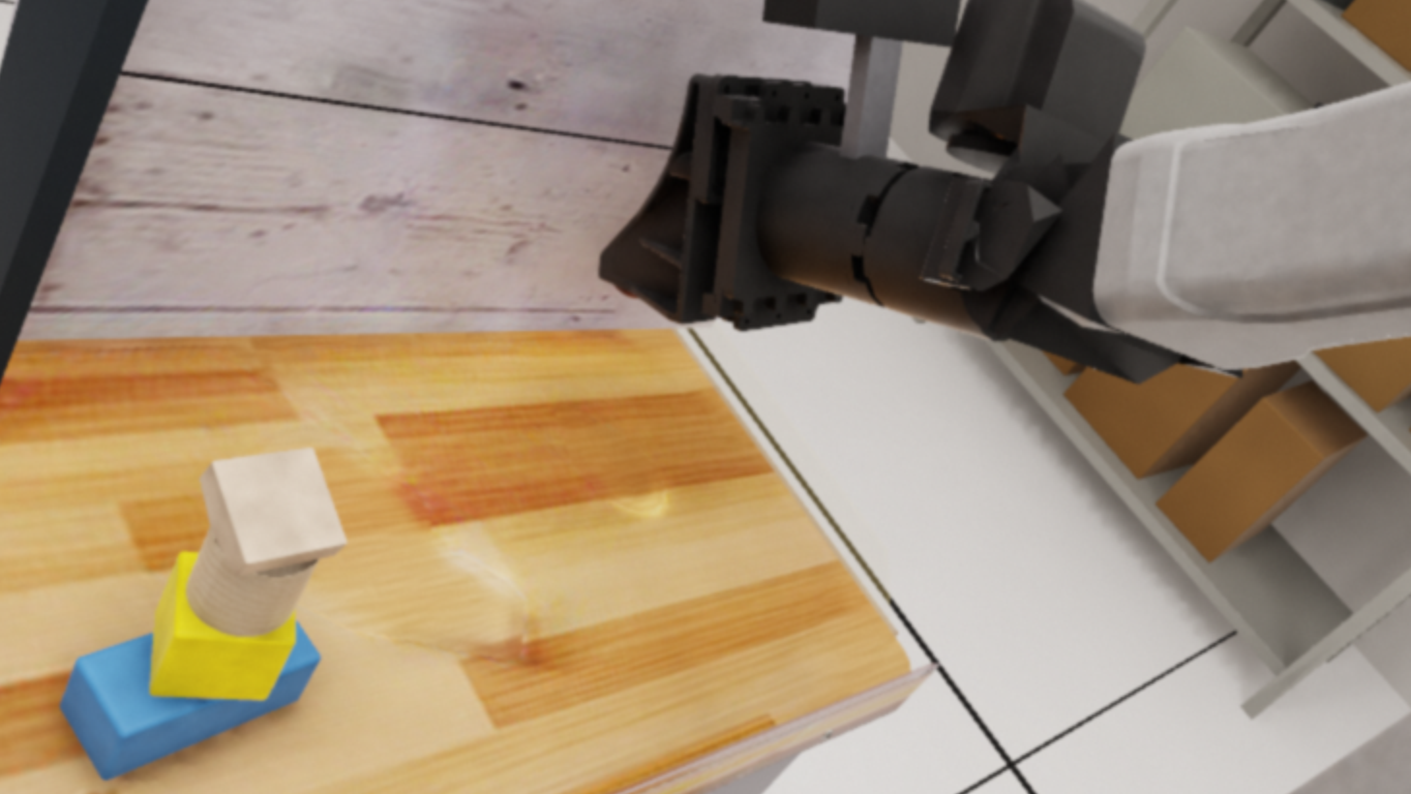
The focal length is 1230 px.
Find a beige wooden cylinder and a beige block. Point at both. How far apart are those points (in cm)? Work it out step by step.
Beige wooden cylinder: at (275, 599), depth: about 35.1 cm
Beige block: at (289, 498), depth: about 34.7 cm
Difference in the image plane: about 3.0 cm
Depth difference = 35.1 - 34.7 = 0.4 cm
Distance = sqrt(difference in the image plane^2 + depth difference^2) = sqrt(3.0^2 + 0.4^2) = 3.0 cm
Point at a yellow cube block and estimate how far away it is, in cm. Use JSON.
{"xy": [231, 674], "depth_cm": 36.6}
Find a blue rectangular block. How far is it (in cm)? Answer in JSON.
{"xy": [155, 731], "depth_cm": 36.1}
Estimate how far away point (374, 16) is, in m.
0.439
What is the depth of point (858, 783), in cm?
157.1
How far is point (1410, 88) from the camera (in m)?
0.288
